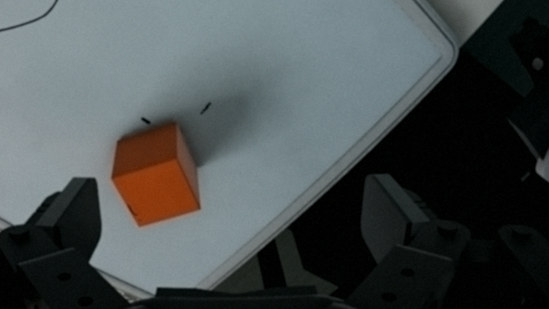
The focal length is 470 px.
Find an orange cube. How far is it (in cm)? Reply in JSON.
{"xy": [146, 190], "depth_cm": 32.3}
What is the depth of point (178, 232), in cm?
41.2
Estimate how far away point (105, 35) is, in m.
0.321
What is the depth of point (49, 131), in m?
0.352
